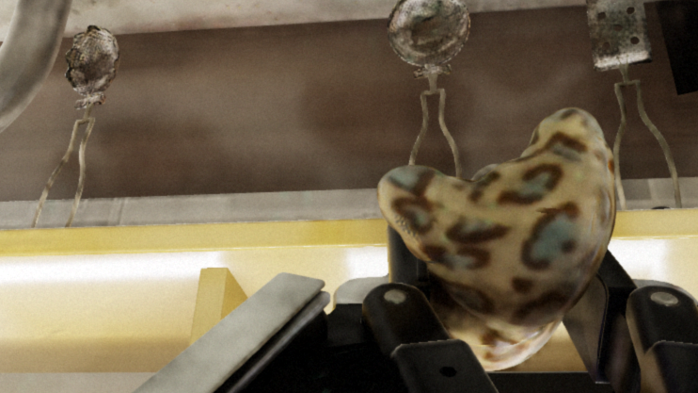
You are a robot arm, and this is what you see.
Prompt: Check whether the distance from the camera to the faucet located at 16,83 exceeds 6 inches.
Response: yes

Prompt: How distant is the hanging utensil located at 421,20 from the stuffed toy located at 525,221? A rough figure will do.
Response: roughly 11 inches

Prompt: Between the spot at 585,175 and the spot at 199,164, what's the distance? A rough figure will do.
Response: roughly 13 inches

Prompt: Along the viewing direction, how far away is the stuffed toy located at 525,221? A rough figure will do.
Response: roughly 5 inches

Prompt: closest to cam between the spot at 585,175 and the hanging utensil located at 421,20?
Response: the spot at 585,175

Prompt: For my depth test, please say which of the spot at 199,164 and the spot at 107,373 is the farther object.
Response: the spot at 199,164

